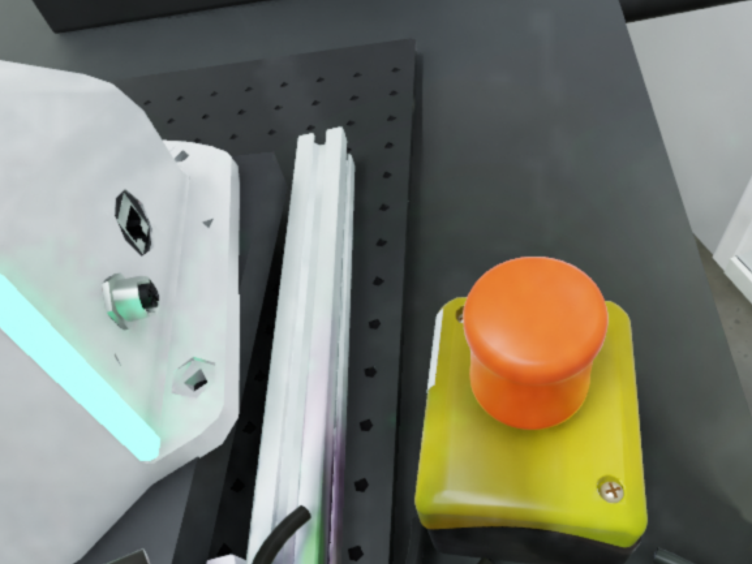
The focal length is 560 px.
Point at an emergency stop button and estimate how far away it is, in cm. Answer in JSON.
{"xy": [528, 364], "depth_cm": 13.6}
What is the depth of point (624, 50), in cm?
35.7
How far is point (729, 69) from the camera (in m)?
1.089
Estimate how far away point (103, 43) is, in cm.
48.5
